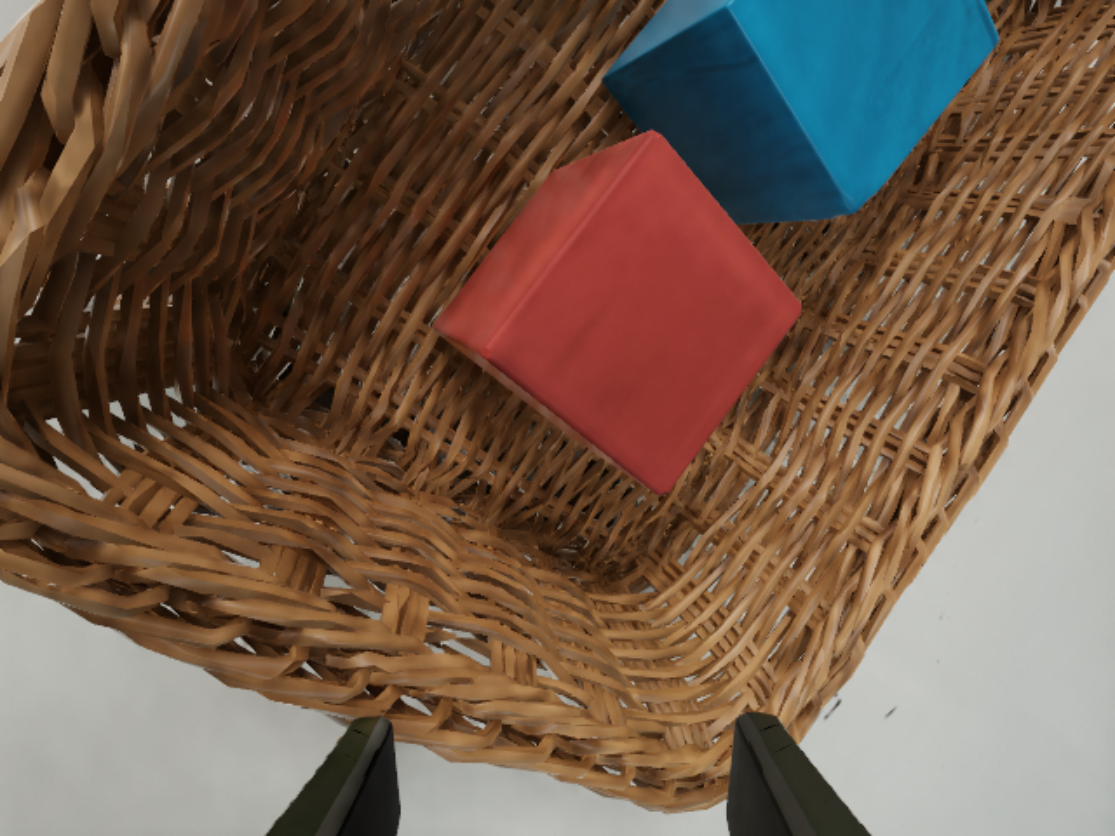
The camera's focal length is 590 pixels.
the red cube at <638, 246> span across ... 6.3 centimetres.
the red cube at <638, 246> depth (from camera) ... 10.3 centimetres.
